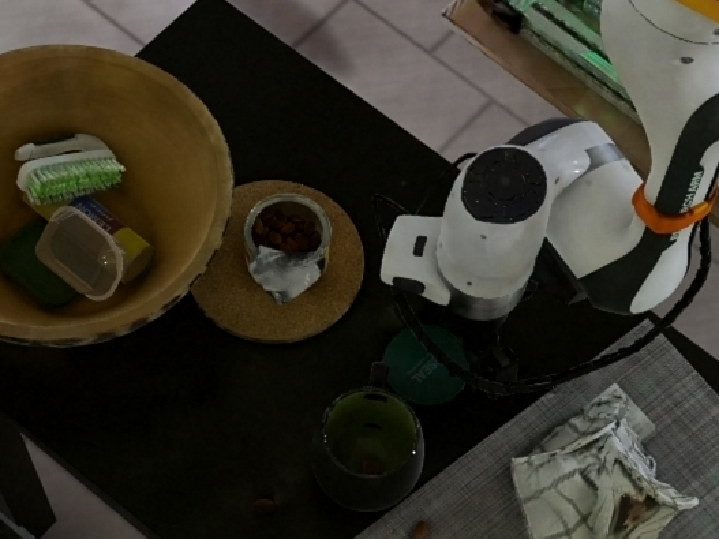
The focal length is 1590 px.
From the lens, the clear plastic container at (x=68, y=227) is about 1.53 metres away.
The camera sees the tin at (x=298, y=238) at a depth of 1.60 metres.
Along the camera's viewing axis, the spot at pixel (x=498, y=475) is 1.54 metres out.
The distance between the lens and the white green scrub brush at (x=37, y=178) is 1.54 metres.
Along the camera's viewing axis, the dark cup at (x=336, y=446) is 1.53 metres out.
The checked white cloth at (x=564, y=489) has a depth from the camera of 1.47 metres.
The distance between the camera and the spot at pixel (x=662, y=496) comes out to 1.42 metres.
